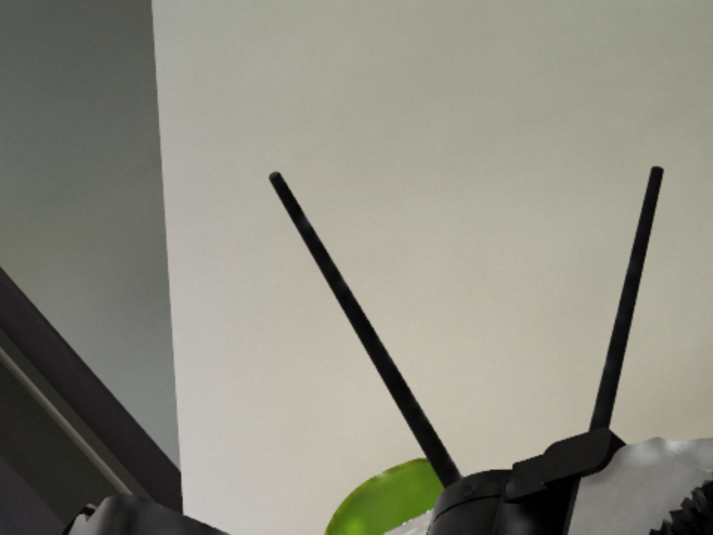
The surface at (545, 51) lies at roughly one hundred fifty-eight centimetres from the camera.
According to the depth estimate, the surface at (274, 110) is one hundred sixty-five centimetres from the camera.
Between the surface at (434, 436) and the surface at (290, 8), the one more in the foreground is the surface at (434, 436).
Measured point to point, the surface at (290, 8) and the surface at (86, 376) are thirty-seven centimetres apart.
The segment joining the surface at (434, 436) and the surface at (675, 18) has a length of thirty-seven centimetres.
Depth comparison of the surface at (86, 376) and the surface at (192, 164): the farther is the surface at (86, 376).
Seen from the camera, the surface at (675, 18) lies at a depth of one hundred fifty-six centimetres.
